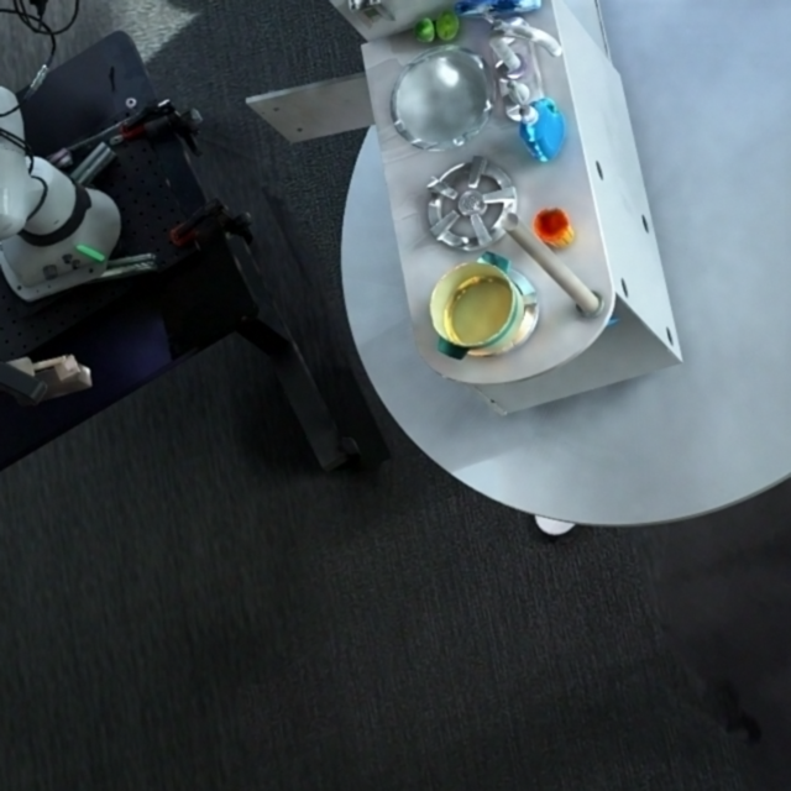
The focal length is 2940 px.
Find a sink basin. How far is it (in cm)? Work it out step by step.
Position in the image: (462, 80)
Opposite edges: (403, 137), (482, 58)
Size in the image = sqrt((482 - 403)^2 + (137 - 58)^2) = 112 px
Physical size: about 16.6 cm
Depth = focal length * physical size / size in the image = 2940 * 16.6 / 112 = 435.8 cm
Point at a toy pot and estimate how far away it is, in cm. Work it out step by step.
Position in the image: (461, 303)
Opposite edges: (467, 263), (486, 354)
Size in the image = sqrt((486 - 467)^2 + (354 - 263)^2) = 93 px
Physical size: about 13.3 cm
Depth = focal length * physical size / size in the image = 2940 * 13.3 / 93 = 420.5 cm
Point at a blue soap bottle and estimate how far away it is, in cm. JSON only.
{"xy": [549, 136], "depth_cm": 419.9}
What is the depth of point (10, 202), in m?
4.569
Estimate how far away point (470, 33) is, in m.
4.356
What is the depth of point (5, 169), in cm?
457.8
